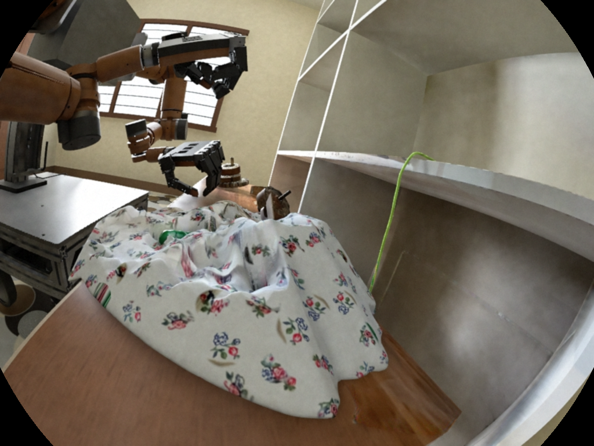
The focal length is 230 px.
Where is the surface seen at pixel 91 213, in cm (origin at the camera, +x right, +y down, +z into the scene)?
(-51.4, -2.4, 40.6)

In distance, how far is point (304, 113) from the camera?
1.14 m

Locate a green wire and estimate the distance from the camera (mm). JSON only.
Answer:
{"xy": [376, 267], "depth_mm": 275}

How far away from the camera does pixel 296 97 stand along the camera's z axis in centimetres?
110.2

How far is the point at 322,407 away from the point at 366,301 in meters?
0.15

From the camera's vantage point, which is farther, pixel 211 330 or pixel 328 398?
pixel 211 330

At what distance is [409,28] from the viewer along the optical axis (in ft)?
1.29

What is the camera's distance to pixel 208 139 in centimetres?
225.9

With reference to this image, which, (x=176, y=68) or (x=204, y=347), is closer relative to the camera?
(x=204, y=347)

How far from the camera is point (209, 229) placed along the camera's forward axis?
1.027 feet

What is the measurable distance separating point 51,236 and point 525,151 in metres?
0.98

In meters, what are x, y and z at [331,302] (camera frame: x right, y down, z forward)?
(0.031, 0.070, 0.192)

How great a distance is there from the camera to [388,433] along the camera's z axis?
0.308 feet

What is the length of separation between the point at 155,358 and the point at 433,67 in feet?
2.98

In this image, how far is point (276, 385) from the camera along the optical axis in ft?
0.39

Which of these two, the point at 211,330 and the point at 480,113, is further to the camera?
the point at 480,113

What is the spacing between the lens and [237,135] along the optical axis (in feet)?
7.63

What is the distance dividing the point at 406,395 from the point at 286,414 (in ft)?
0.32

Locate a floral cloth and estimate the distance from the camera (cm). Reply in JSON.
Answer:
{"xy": [242, 290], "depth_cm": 18.0}
